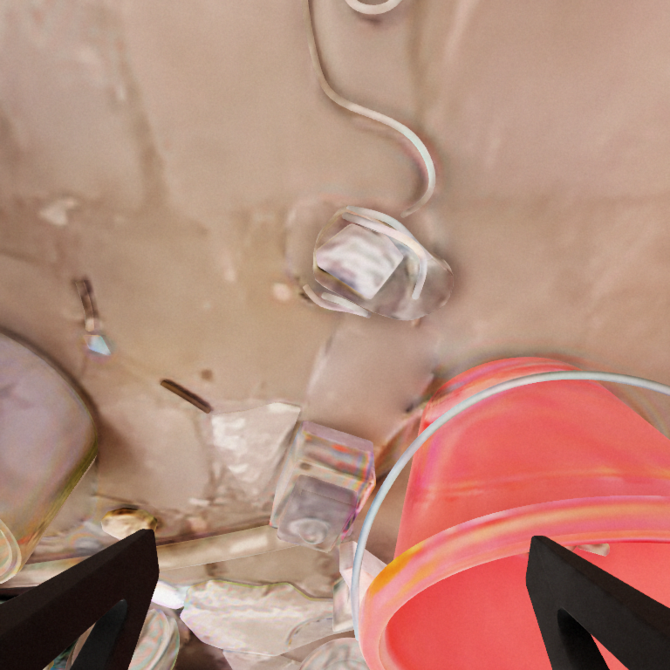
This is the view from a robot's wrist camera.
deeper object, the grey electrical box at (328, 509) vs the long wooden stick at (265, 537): the long wooden stick
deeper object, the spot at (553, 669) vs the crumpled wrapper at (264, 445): the crumpled wrapper at (264, 445)
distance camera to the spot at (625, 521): 12.7 cm
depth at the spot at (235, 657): 49.4 cm
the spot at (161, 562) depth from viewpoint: 36.1 cm
